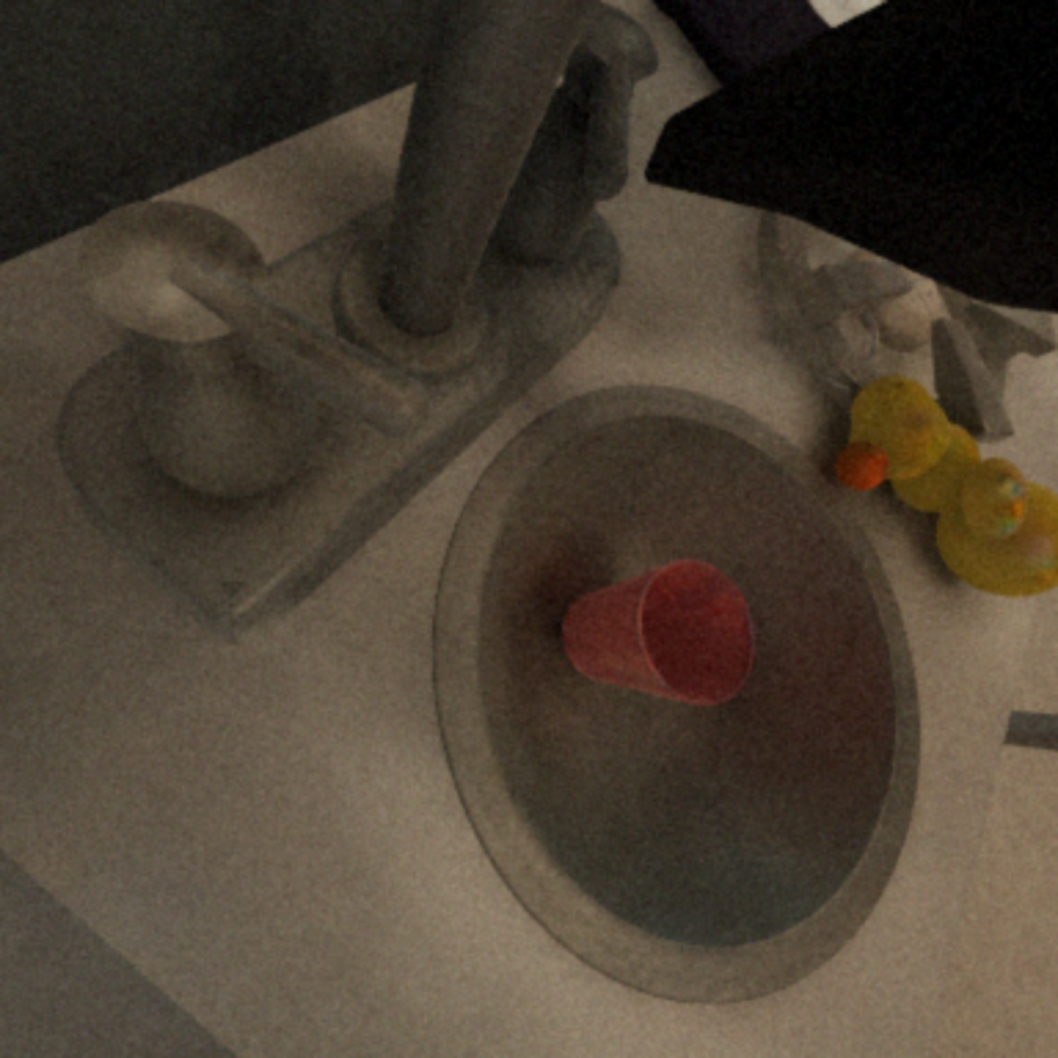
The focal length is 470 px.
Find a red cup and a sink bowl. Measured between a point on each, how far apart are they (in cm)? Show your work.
Red cup: pixel (712, 632), depth ≈ 15.6 cm
Sink bowl: pixel (745, 814), depth ≈ 15.4 cm
Offset across the image ≈ 6.0 cm
Depth offset = 15.6 - 15.4 = 0.2 cm
Distance = √(offset across the image² + depth offset²) = √(6.0² + 0.2²) = 6.0 cm
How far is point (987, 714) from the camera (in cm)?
16.2
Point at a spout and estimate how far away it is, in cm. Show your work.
Location: (444, 180)
Edge pixels: (407, 126), (517, 174)
Size in the image = √((517 - 407)² + (174 - 126)²) = 120 px
Actual size ≈ 1.8 cm
Depth = focal length × actual size / size in the image = 470 × 1.8 / 120 = 7.0 cm
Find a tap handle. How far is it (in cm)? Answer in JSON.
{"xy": [219, 343], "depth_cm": 5.7}
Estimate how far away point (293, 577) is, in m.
0.09
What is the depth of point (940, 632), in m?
0.17
